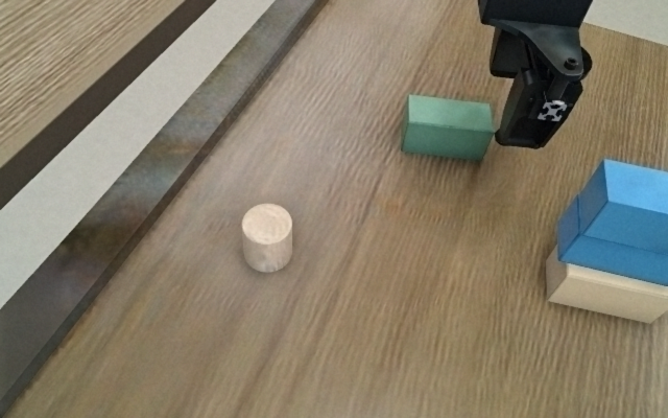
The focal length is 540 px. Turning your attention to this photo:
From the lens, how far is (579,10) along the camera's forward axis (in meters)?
0.252

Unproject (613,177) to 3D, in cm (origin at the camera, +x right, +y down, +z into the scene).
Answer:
(14.1, -1.6, 27.4)

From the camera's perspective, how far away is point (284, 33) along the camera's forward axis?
1.555 feet

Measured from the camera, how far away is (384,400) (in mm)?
285

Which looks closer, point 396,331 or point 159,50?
point 159,50

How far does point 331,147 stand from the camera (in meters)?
0.395

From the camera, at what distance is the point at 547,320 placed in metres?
0.322

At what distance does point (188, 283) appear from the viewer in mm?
319

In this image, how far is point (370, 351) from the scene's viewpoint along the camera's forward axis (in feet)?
0.989

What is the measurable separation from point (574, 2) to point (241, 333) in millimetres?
237

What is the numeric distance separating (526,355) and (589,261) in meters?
0.064

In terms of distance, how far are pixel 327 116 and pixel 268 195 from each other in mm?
89

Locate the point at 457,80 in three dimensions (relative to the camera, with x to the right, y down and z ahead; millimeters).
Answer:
(104, -107, 453)

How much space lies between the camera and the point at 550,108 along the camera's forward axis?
9.93 inches

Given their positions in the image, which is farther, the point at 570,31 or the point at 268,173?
the point at 268,173

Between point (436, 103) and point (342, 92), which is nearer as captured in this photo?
point (436, 103)

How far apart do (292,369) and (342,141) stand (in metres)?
0.176

